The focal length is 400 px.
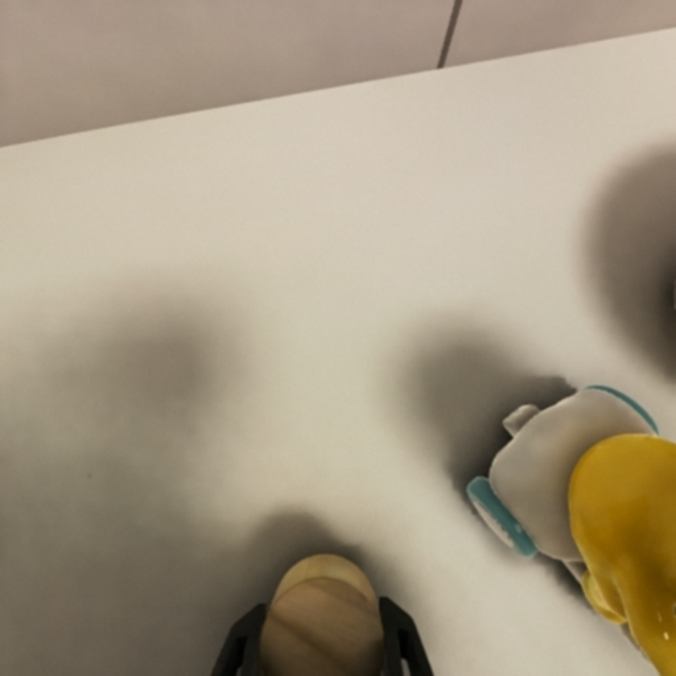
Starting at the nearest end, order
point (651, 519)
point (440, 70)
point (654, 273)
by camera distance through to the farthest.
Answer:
point (651, 519)
point (654, 273)
point (440, 70)

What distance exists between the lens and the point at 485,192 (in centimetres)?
16.5

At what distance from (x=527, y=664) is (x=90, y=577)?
0.144 metres

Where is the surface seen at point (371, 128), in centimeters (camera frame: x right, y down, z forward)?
(1.4, -8.9, 17.2)

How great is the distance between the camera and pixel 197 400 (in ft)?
0.482

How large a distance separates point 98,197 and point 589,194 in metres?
0.201

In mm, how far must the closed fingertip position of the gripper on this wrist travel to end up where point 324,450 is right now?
47

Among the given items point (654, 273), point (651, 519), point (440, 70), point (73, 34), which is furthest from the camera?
point (440, 70)

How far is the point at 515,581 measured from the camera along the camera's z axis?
13.3cm

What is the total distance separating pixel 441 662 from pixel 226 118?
21.9cm

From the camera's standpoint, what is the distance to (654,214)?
0.532 ft

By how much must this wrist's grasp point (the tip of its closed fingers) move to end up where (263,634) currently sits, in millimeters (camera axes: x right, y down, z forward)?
(-15, -2, -11)

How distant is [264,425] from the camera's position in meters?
0.145

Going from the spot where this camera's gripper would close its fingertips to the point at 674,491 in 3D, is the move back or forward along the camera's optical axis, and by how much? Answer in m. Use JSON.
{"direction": "back", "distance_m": 0.022}

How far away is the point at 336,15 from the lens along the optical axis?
148mm

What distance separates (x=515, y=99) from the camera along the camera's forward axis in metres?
0.175

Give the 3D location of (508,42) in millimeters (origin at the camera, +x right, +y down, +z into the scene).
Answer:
(74, -128, 175)

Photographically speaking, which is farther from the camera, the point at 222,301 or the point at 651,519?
the point at 222,301

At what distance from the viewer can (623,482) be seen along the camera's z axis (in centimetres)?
9.3

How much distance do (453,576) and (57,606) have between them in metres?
0.131

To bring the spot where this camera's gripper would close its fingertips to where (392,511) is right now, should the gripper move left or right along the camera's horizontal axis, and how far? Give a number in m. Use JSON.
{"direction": "right", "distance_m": 0.023}

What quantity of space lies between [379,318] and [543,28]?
0.475 feet

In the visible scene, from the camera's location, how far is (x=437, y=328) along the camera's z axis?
0.152 m

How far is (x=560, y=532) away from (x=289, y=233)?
0.134 m

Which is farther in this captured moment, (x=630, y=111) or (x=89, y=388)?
(x=630, y=111)

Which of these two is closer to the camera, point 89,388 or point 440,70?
point 89,388

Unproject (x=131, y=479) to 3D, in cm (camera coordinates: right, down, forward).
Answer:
(-7.2, 5.0, 14.1)
